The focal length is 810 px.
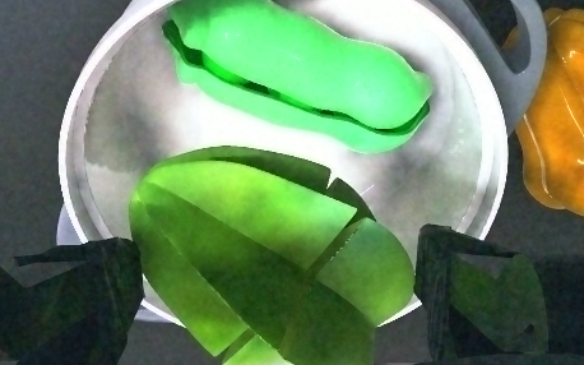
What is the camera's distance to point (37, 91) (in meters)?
0.26

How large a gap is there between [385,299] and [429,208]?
0.08 m

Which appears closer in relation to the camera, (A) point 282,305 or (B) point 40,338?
(B) point 40,338

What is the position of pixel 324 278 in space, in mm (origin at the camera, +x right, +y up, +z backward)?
(7, -20, -166)

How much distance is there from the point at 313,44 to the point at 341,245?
0.08 metres

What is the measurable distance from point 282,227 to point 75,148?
0.08m

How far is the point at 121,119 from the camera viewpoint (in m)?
0.26

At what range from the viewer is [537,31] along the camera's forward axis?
19.9 cm

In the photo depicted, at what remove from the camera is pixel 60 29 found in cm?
24.8

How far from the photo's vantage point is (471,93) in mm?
215

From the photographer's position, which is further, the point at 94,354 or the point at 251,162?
the point at 251,162

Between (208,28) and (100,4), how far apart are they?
0.148 ft

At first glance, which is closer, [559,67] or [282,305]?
[282,305]

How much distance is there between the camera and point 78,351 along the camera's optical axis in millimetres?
145

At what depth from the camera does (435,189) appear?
252 millimetres

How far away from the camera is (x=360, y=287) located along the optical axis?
6.61 inches

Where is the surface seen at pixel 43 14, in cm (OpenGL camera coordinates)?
(-7.4, 5.0, -24.5)

